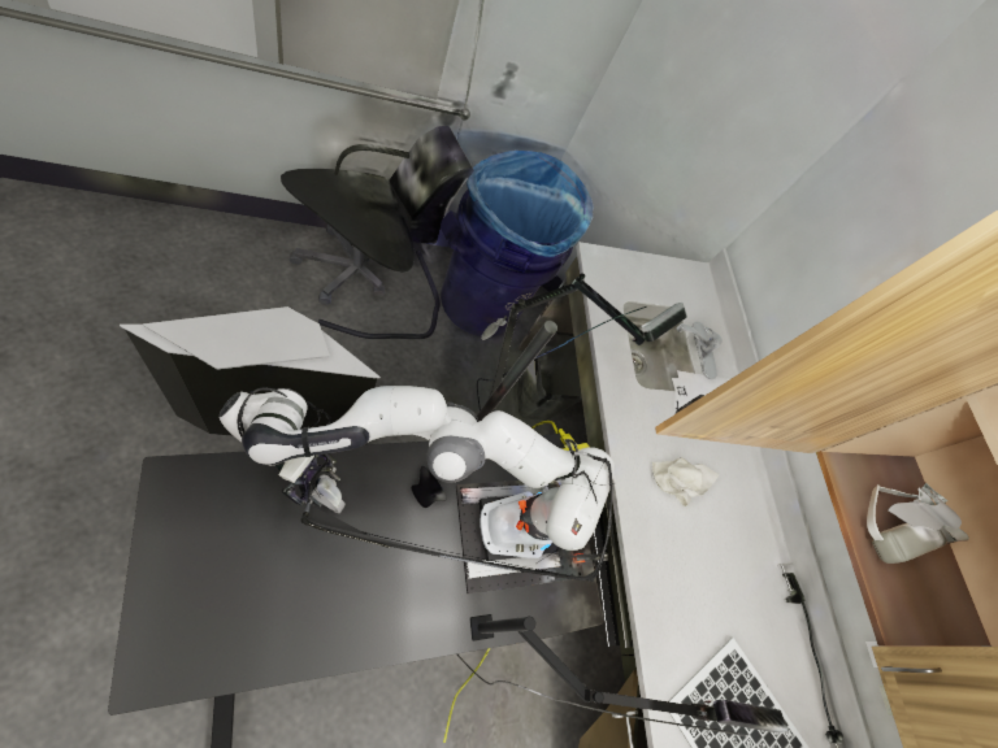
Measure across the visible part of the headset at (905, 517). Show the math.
Real span ≈ 18.5 cm
Opposite edges: (868, 530), (945, 504)
Span in pixels = √((945 − 868)² + (530 − 504)²) = 81 px
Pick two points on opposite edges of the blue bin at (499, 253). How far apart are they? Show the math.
Real span ≈ 94.4 cm
Opposite edges: (449, 319), (557, 158)
Span in pixels = √((557 − 449)² + (319 − 158)²) = 194 px
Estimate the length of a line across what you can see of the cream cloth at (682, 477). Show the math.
Real span ≈ 17.4 cm
Opposite edges: (662, 462), (705, 493)
Span in pixels = √((705 − 662)² + (493 − 462)²) = 53 px
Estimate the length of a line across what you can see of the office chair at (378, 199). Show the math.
Real span ≈ 55.9 cm
Opposite edges: (366, 144), (394, 271)
Span in pixels = √((394 − 366)² + (271 − 144)²) = 130 px
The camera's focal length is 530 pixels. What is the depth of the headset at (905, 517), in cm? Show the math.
Distance = focal length × real span ÷ span in pixels = 530 × 18.5 ÷ 81 = 121.0 cm
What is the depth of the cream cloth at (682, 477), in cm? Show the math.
Distance = focal length × real span ÷ span in pixels = 530 × 17.4 ÷ 53 = 174.0 cm
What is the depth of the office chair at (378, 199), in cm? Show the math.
Distance = focal length × real span ÷ span in pixels = 530 × 55.9 ÷ 130 = 227.9 cm
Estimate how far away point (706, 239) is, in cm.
228.8
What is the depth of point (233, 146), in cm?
236.9
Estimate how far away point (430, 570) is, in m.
1.46
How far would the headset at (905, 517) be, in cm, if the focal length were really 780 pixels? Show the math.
Distance = focal length × real span ÷ span in pixels = 780 × 18.5 ÷ 81 = 178.1 cm
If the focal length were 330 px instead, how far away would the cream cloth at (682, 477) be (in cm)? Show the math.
Distance = focal length × real span ÷ span in pixels = 330 × 17.4 ÷ 53 = 108.3 cm
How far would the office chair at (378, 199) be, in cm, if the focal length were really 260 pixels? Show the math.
Distance = focal length × real span ÷ span in pixels = 260 × 55.9 ÷ 130 = 111.8 cm
